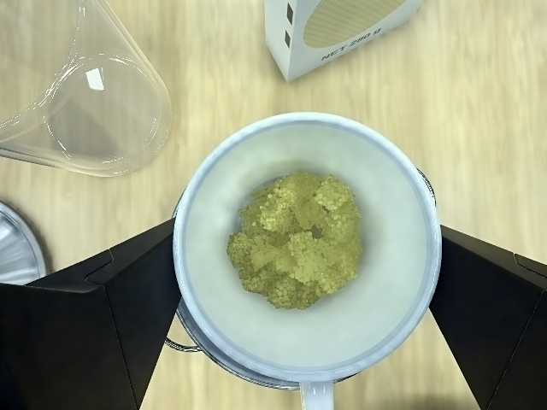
(1) What's the range from the camera to the white mug at x=398, y=187? Answer in metres. Return JSON.
Solution: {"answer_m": 0.096}
(2) Point x=436, y=312 — depth? Answer in metres. Return JSON.
Solution: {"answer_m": 0.090}
(3) Which sits further from the lens, point x=451, y=307 or point x=289, y=81? Return JSON.
Solution: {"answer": "point x=289, y=81"}
